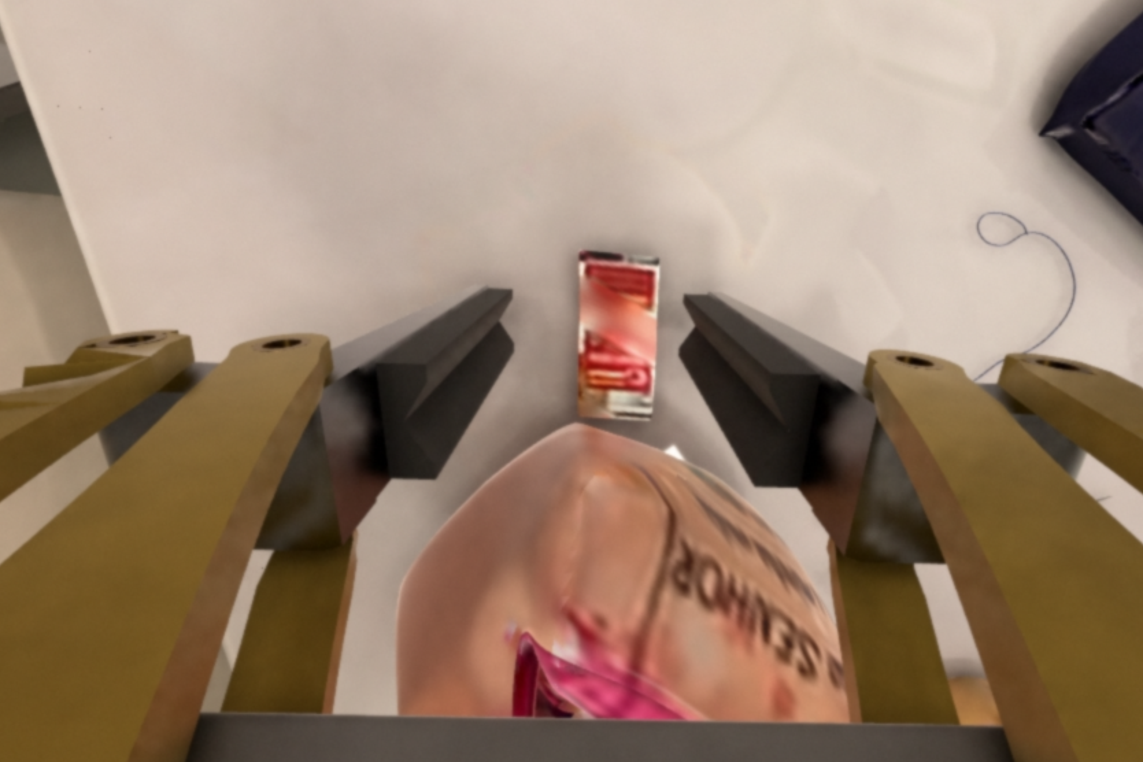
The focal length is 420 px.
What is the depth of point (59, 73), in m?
0.152
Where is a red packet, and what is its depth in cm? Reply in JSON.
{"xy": [617, 326], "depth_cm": 15.3}
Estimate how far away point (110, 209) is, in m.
0.154
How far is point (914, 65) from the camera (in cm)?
15.5
